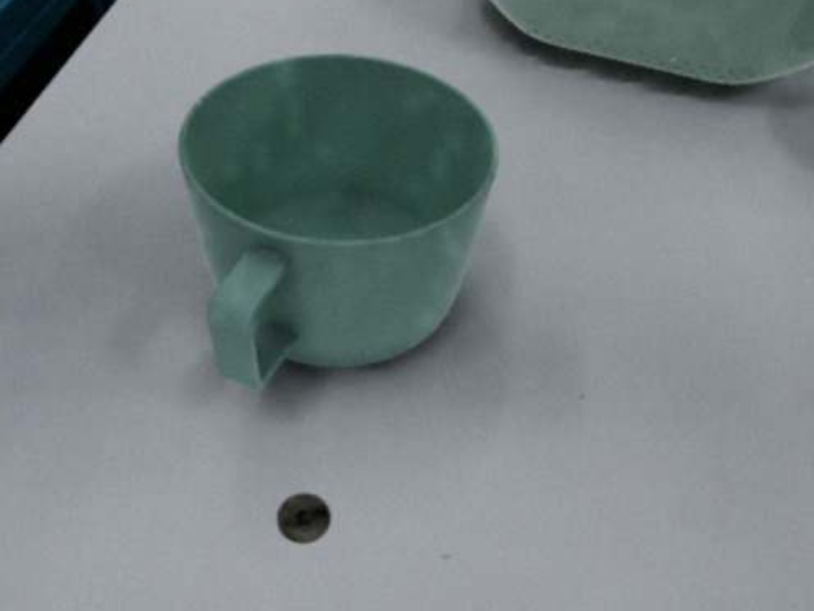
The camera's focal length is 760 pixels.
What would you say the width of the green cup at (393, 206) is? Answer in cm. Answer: 11.1 cm.
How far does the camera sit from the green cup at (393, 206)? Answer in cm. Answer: 38.3 cm.
